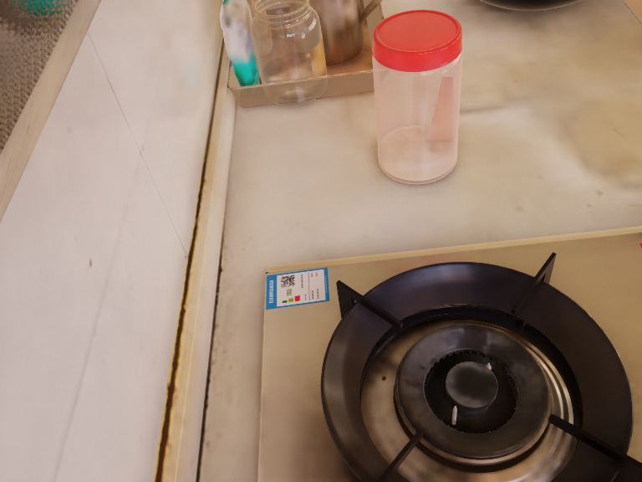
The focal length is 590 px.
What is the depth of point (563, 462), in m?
0.47
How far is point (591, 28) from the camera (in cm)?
91.9
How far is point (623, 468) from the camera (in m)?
0.41
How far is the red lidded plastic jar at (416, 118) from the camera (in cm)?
68.4
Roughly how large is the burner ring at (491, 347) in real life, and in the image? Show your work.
Real size ≈ 12.3 cm
Opposite edges: (399, 367), (546, 416)
Size in the image = √((546 − 399)² + (416 − 367)²) = 155 px
